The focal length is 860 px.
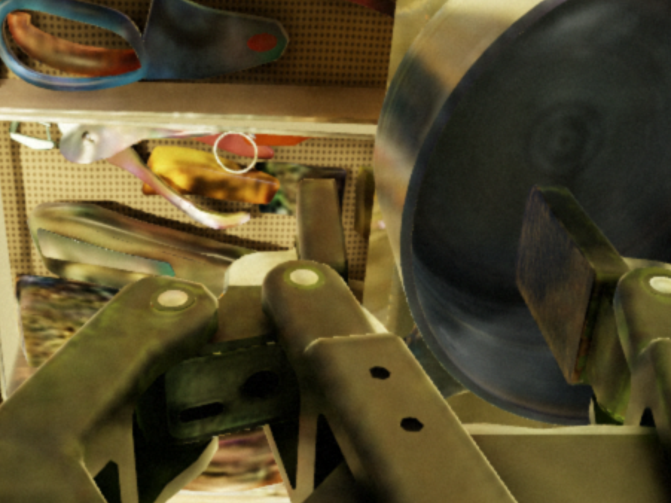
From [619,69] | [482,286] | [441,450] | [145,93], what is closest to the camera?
[441,450]

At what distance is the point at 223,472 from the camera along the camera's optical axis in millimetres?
410

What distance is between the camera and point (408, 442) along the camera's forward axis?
85mm

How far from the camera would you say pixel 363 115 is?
38.0 cm

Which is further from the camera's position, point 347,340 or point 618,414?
point 618,414

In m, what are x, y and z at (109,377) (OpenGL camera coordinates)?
(-0.026, -0.015, -0.099)

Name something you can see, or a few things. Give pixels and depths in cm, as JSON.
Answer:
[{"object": "blue scissors", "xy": [170, 39], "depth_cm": 36.4}]

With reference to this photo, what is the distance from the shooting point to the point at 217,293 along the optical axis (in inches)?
16.22

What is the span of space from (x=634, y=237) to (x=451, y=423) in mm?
166

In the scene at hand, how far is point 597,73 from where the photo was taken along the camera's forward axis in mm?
214

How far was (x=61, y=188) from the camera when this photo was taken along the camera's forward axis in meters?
0.412

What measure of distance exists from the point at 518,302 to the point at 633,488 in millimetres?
149

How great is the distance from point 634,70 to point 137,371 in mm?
160

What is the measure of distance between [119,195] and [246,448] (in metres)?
0.138

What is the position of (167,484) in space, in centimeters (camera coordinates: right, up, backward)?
(-2.3, -3.2, -11.6)

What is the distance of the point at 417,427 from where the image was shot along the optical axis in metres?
0.089

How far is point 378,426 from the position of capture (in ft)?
0.287

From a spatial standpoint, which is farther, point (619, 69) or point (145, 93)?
point (145, 93)
